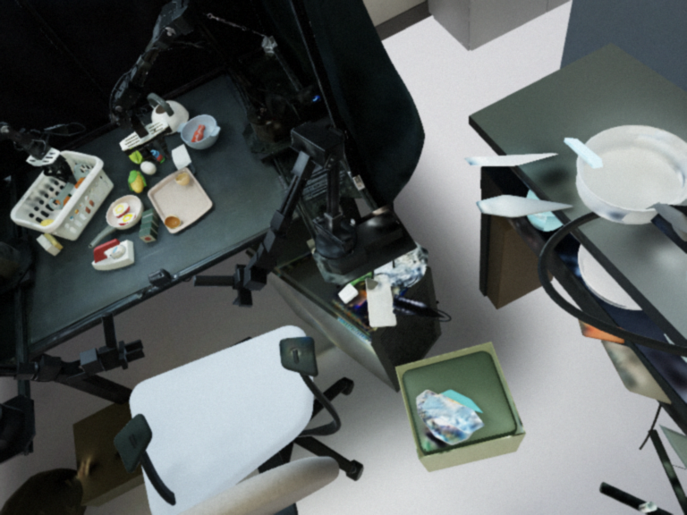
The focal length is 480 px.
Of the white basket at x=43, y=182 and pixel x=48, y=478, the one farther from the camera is pixel x=48, y=478.
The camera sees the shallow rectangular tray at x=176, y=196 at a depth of 1.46 m.
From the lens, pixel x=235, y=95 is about 1.64 m away.
